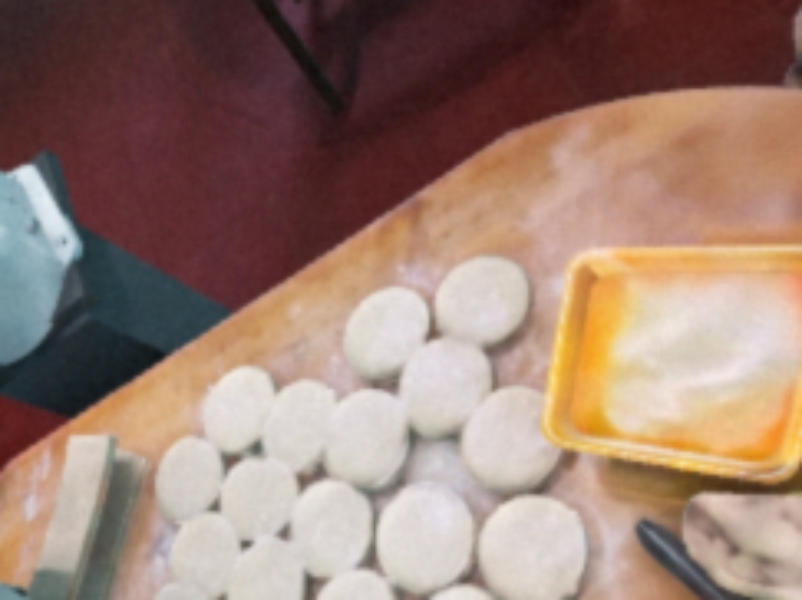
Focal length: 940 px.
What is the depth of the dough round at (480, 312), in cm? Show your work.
True span ≈ 6.5 cm
Edge pixels: (469, 342), (501, 257)
Span in the image = √((501 - 469)² + (342 - 257)²) = 91 px
Distance from the camera = focal length · true span / span in the image = 940 · 6.5 / 91 = 67.1 cm
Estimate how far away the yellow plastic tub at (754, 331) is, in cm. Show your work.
True span ≈ 13.6 cm
Edge pixels: (672, 468), (709, 247)
Span in the image = √((709 - 672)² + (468 - 247)²) = 224 px
Distance from the camera = focal length · true span / span in the image = 940 · 13.6 / 224 = 57.1 cm
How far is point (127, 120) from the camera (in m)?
2.083
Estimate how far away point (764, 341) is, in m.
0.540
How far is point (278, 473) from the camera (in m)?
0.719
